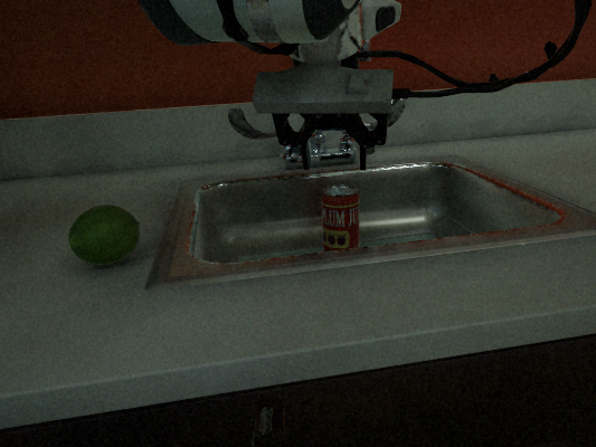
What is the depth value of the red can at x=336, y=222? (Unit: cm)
64.7

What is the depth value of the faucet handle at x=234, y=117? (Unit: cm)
71.2

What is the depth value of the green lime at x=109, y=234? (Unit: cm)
41.1

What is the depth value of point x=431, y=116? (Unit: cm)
88.5

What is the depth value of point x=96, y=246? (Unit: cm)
40.9

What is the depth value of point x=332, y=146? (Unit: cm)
87.2

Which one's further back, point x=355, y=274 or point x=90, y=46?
point x=90, y=46

